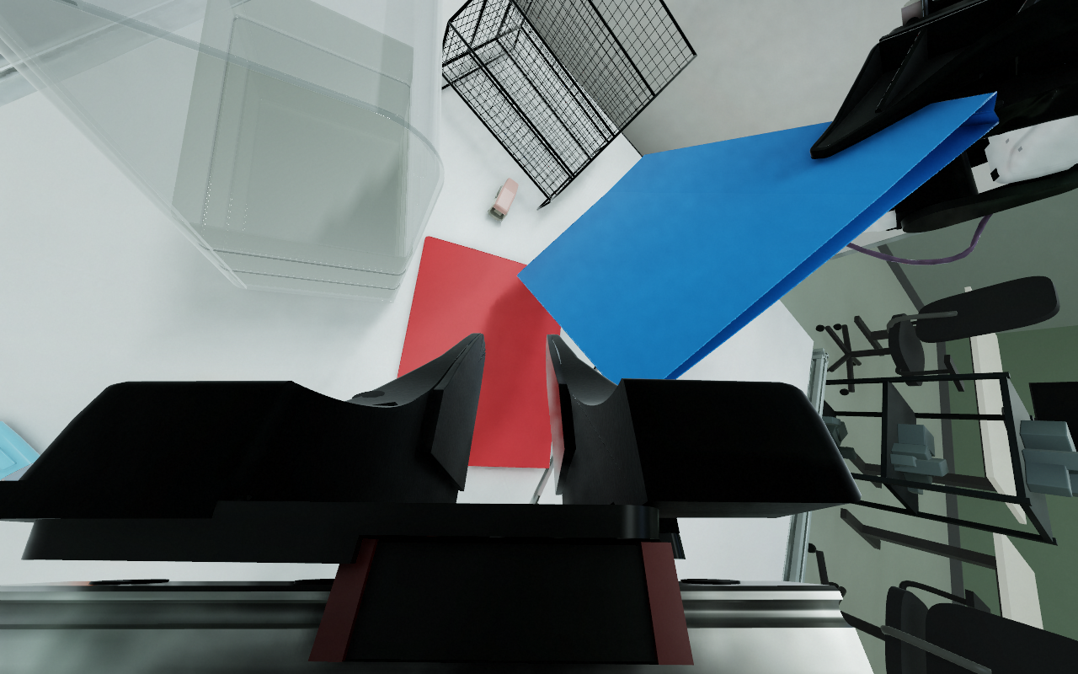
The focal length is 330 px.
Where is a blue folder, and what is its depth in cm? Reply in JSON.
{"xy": [645, 255], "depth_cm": 27.3}
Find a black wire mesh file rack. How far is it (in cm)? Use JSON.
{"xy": [611, 141], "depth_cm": 49.6}
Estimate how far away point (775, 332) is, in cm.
93.1
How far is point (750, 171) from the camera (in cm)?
25.4
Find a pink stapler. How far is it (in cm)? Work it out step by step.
Pixel: (504, 206)
Endpoints: (494, 218), (513, 180)
Apparent span = √((513 − 494)² + (218 − 180)²) = 42 px
Physical span ≈ 6.8 cm
Distance from the camera = focal length × physical span ÷ apparent span = 330 × 6.8 ÷ 42 = 53.4 cm
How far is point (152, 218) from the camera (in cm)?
34.4
